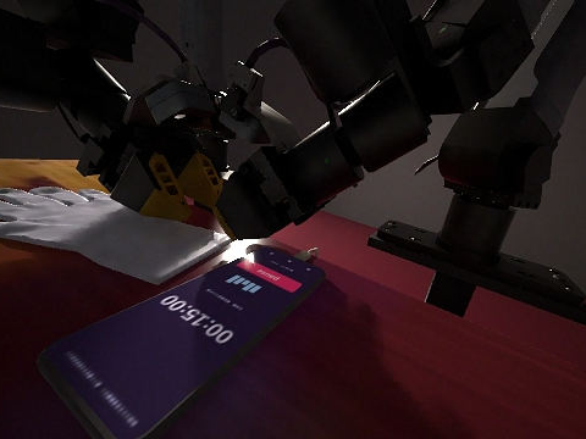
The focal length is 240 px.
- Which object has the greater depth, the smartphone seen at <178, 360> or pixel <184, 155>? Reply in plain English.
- I'd go with pixel <184, 155>.
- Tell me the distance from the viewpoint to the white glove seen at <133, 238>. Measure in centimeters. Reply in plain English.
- It's 24.0cm away.
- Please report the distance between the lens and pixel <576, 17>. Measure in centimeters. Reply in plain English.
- It's about 16.1cm away.
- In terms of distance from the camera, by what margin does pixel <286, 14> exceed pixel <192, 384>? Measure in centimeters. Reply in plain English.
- It's 2.3cm deeper.
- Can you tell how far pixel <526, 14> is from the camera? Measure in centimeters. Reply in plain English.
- Roughly 14.2cm from the viewpoint.
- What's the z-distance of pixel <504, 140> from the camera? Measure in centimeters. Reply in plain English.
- About 17.5cm.
